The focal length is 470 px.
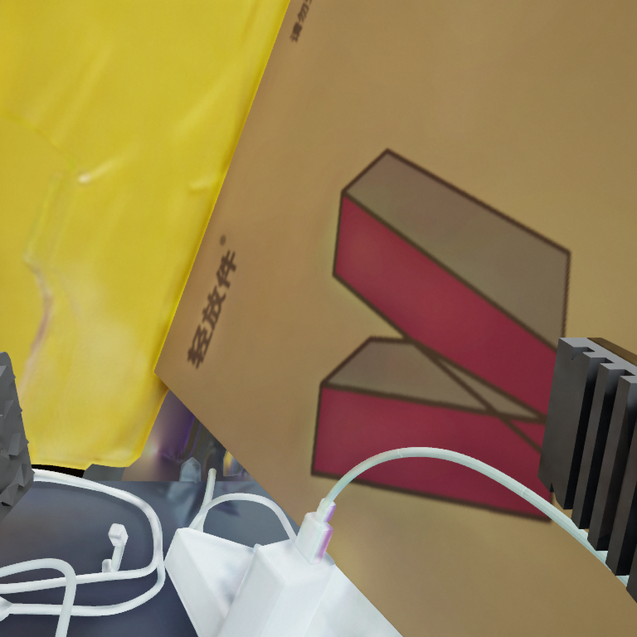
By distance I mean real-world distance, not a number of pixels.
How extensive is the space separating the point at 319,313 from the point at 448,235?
8.3cm

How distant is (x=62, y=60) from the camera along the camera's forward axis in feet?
0.90

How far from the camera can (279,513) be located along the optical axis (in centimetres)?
29.1

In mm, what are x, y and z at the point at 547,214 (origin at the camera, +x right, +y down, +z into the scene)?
(90, -41, 185)

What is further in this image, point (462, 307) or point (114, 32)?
point (114, 32)

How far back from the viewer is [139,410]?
382mm

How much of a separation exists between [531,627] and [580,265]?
5.05 inches

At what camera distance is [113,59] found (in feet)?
0.94

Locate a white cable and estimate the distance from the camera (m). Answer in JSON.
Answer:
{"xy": [469, 462], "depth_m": 0.169}

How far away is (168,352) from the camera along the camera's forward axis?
0.37 m

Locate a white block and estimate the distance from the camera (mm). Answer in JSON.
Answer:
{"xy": [221, 571], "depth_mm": 280}

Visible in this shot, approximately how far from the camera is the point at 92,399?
0.35m

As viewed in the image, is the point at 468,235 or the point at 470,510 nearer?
the point at 470,510

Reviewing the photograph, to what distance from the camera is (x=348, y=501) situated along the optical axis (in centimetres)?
22.6

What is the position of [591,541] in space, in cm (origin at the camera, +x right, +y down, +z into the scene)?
(3.6, 3.0, 6.3)

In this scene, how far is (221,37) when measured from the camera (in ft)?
1.05

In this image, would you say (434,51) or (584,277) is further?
(434,51)

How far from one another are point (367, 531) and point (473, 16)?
9.78 inches

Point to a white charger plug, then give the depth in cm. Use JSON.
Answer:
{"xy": [287, 566], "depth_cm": 20.6}

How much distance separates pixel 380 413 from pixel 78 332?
229 millimetres
